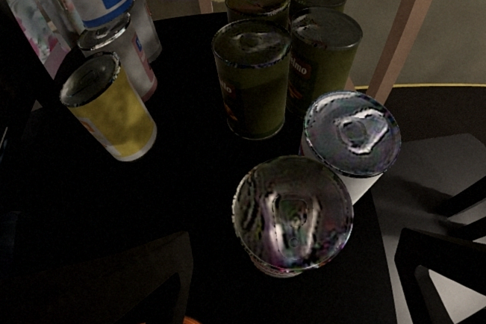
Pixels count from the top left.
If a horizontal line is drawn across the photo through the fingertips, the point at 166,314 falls below it.
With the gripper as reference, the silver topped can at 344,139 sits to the right.
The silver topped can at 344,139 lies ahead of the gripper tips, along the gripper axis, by 6 centimeters.
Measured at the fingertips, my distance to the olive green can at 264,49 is 13 centimeters.
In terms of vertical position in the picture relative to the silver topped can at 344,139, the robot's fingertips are further down.
